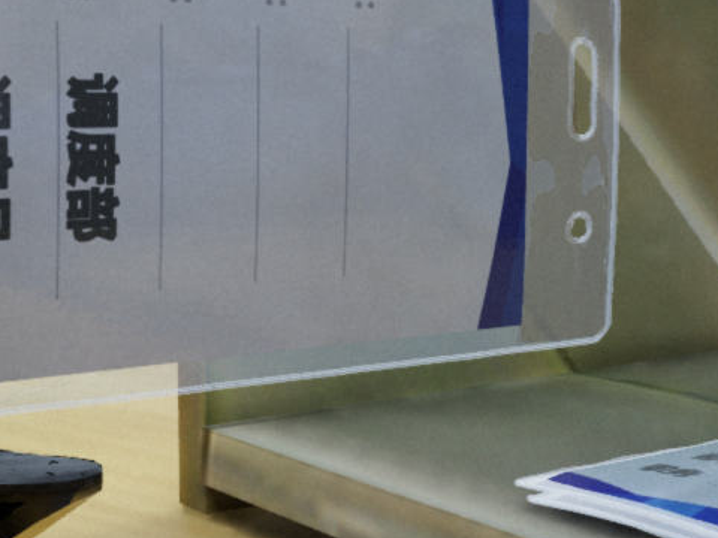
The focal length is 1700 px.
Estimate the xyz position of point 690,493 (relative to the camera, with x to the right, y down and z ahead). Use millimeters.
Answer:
(53, 36, 270)

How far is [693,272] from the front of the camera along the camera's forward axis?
437mm

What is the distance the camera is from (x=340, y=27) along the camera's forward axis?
0.217 meters

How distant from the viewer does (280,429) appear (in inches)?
14.14

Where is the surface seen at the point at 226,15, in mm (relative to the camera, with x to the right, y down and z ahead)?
(-16, -31, 208)

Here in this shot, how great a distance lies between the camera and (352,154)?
22.0 centimetres

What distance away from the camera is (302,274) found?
218 mm

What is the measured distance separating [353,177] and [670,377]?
205mm

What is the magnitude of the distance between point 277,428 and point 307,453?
25 millimetres

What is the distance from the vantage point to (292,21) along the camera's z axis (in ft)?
0.699

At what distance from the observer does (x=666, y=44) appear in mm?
425

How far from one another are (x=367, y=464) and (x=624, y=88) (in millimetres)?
139

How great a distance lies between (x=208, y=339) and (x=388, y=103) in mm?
39

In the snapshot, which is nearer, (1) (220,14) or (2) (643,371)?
(1) (220,14)

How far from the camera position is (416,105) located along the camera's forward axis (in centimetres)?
22.4
